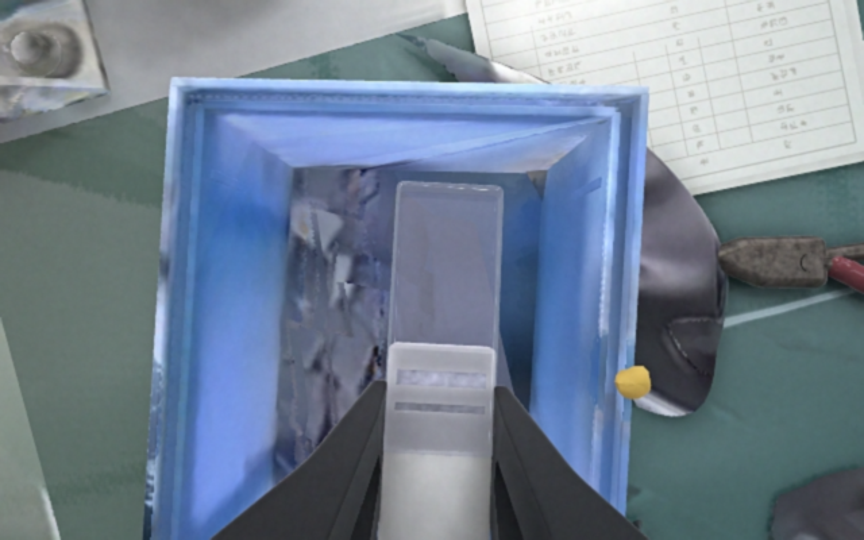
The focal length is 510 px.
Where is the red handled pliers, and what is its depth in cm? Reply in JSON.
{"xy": [789, 258], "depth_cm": 18.5}
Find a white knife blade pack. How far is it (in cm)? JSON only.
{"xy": [442, 469], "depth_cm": 10.0}
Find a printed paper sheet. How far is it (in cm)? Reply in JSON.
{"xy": [735, 182], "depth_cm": 19.2}
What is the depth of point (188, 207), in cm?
12.5
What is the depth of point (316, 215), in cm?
19.2
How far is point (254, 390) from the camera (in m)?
0.165
